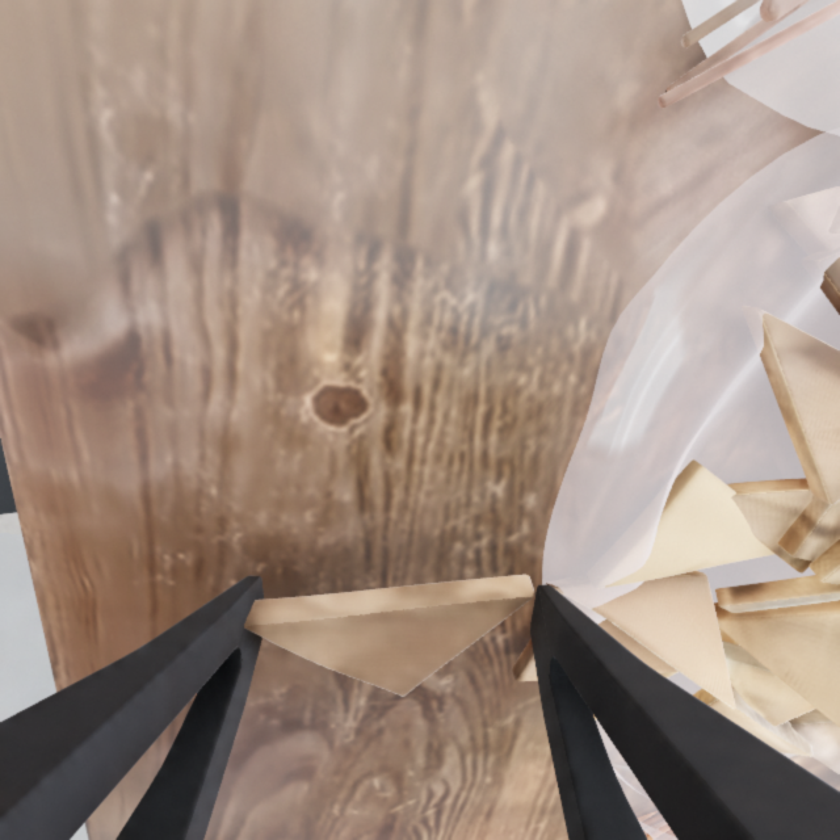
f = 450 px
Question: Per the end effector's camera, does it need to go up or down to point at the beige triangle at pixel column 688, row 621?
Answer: Down

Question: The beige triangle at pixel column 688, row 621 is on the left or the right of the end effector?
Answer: Right

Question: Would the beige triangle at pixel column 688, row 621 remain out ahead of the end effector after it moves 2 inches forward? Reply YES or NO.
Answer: NO

